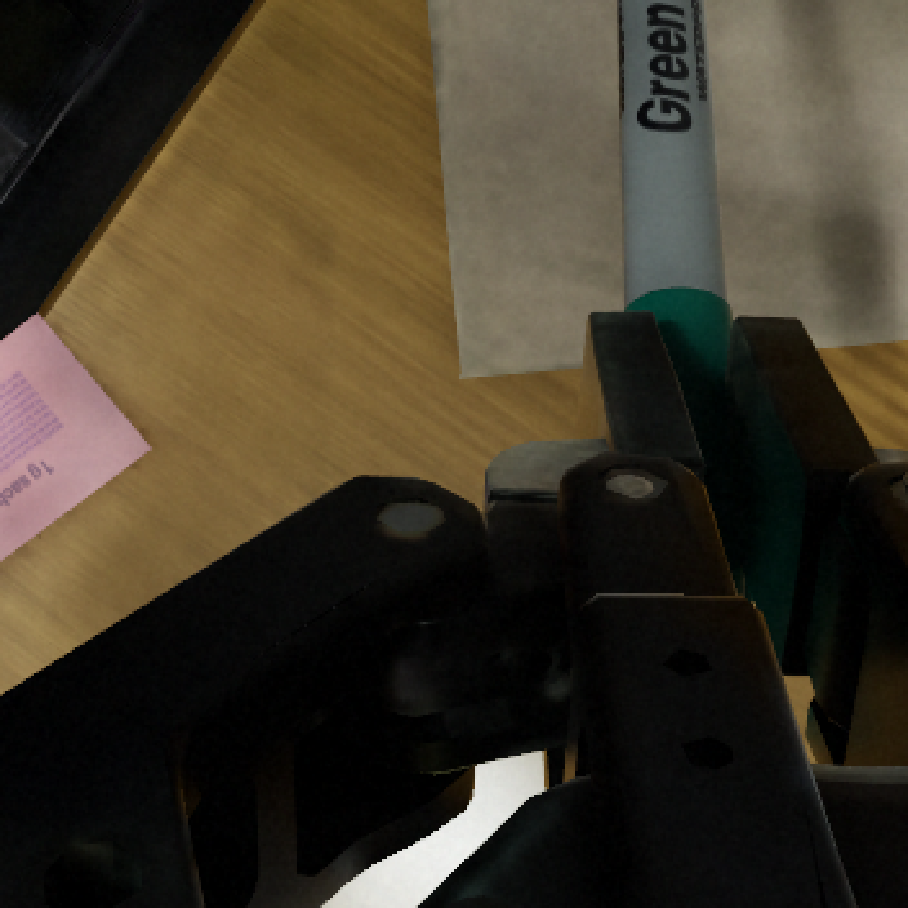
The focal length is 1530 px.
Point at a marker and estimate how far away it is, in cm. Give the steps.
Pixel: (687, 202)
Opposite edges: (619, 45), (706, 40)
Apparent size = sqrt((706 - 619)^2 + (45 - 40)^2) = 87 px
Physical size ≈ 1.1 cm
Distance = focal length * physical size / apparent size = 1530 * 1.1 / 87 = 19.3 cm
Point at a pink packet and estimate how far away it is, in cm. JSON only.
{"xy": [1, 416], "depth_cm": 31.0}
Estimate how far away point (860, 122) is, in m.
0.31
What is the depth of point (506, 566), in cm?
12.2
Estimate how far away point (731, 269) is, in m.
0.31
